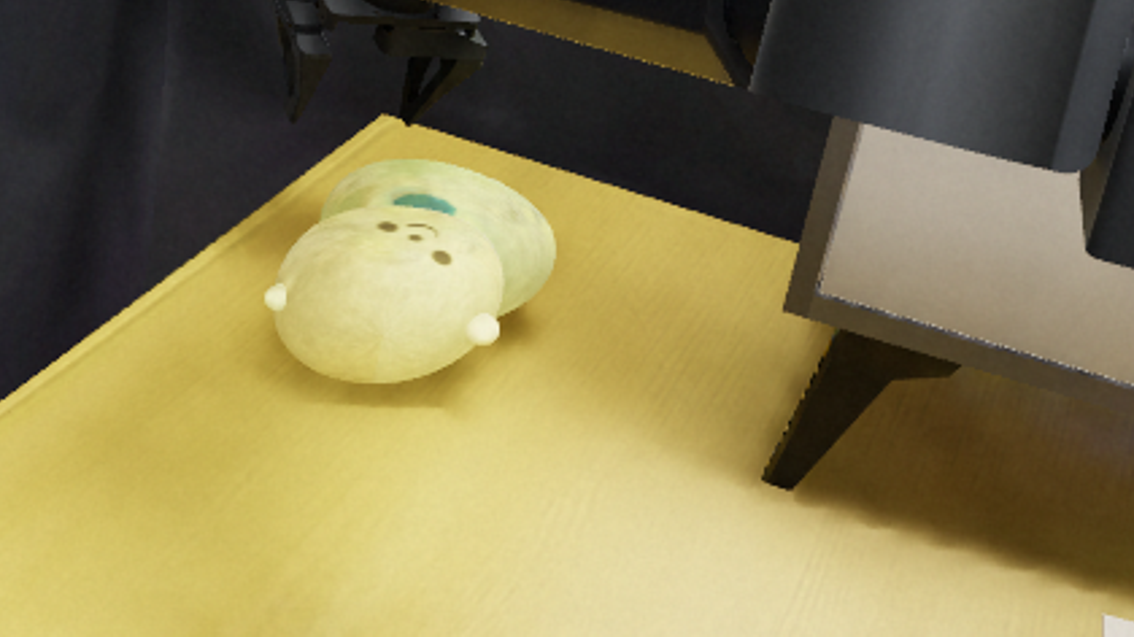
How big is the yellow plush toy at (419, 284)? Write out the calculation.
True size ≈ 13.2 cm
Edges: (321, 215), (496, 338)
Apparent size = √((496 − 321)² + (338 − 215)²) = 214 px
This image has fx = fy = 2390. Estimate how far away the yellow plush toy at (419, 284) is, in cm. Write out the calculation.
Distance from the camera = focal length × true size / apparent size = 2390 × 13.2 / 214 = 147.4 cm
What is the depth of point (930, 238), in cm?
132.1
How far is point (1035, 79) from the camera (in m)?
0.82
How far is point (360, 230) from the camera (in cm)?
138.5
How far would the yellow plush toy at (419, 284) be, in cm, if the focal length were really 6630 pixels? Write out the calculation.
Distance from the camera = focal length × true size / apparent size = 6630 × 13.2 / 214 = 409.0 cm
